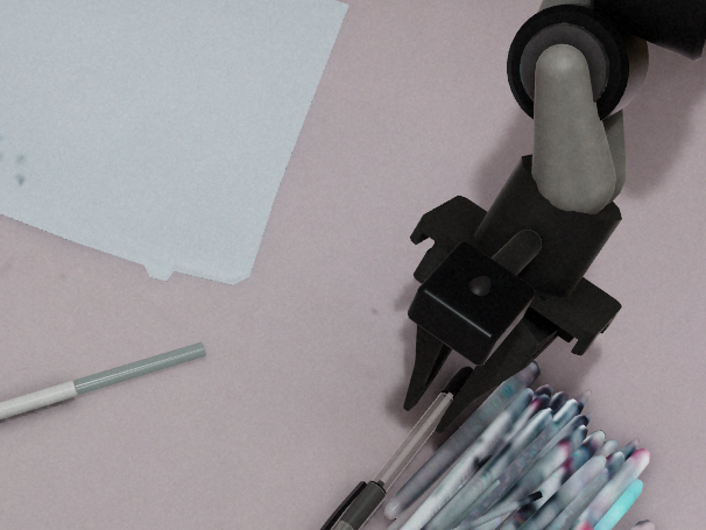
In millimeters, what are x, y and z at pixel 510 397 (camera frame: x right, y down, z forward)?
(85, 72, 868)

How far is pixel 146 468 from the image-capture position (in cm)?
83.9

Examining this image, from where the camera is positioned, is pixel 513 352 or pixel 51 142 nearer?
pixel 513 352

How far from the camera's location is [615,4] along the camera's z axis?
729 millimetres

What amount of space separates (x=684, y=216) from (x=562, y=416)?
16.1cm

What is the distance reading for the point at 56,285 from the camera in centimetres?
88.3

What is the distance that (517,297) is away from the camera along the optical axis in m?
0.71

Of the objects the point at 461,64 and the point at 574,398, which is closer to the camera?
the point at 574,398

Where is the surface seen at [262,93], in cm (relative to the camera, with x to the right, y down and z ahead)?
(-5.3, -10.0, 95.0)

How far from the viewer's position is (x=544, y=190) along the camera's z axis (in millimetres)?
756

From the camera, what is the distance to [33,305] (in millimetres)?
876

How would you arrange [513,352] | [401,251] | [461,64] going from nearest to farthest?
[513,352] → [401,251] → [461,64]

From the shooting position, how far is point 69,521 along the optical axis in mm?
822

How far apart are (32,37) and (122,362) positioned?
0.704 feet

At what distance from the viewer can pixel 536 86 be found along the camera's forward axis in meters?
0.74

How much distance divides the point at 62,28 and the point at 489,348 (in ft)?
1.27

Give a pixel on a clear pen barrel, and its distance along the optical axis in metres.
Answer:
[423,430], 0.852 metres

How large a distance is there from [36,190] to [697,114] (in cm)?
39.5
